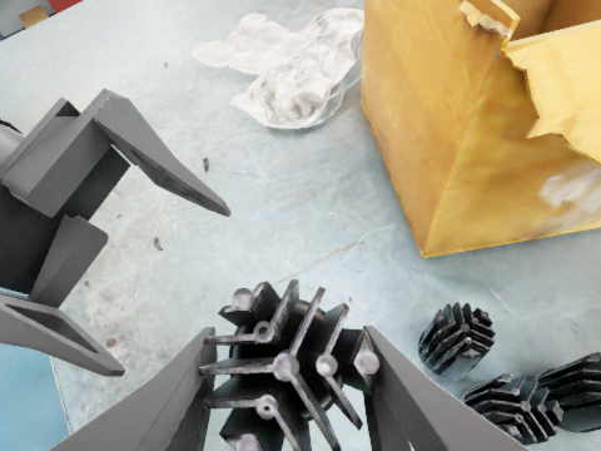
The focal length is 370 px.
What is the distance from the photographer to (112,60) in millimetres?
721

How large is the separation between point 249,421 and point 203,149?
499 mm

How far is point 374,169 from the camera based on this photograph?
488 millimetres

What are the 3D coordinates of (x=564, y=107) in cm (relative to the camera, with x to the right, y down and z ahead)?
(13.2, -6.0, 19.9)

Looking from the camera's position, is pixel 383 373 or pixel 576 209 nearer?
pixel 383 373

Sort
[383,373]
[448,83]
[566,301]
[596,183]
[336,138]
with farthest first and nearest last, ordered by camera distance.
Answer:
1. [336,138]
2. [566,301]
3. [596,183]
4. [448,83]
5. [383,373]

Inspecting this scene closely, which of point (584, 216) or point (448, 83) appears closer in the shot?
point (448, 83)

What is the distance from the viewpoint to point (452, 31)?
0.246 metres

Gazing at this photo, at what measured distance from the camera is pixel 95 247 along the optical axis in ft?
0.705

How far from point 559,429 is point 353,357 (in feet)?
1.085

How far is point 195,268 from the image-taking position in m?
0.439

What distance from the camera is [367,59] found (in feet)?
1.524

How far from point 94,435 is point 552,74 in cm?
24.2

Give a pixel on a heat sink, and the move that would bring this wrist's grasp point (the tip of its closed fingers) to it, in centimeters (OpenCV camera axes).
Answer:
[460,345], offset (12.4, 5.4, 17.5)

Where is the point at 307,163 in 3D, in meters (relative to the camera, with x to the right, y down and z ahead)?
(0.008, -0.085, 0.508)

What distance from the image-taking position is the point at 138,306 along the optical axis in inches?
16.56

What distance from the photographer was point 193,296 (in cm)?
42.0

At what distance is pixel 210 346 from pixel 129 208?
0.456m
